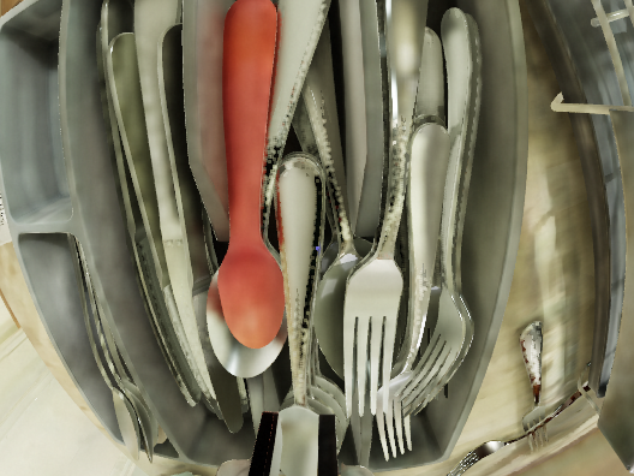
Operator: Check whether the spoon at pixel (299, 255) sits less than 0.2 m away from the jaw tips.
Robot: Yep.
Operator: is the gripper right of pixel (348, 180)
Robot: Nope.
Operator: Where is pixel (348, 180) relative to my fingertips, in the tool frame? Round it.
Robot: Right 0.02 m, up 0.10 m, forward 0.04 m.
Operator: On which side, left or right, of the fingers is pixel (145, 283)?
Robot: Left.
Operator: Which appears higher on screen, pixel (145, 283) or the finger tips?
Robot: Pixel (145, 283).
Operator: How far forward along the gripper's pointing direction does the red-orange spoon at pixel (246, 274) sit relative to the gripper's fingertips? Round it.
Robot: 0.04 m.
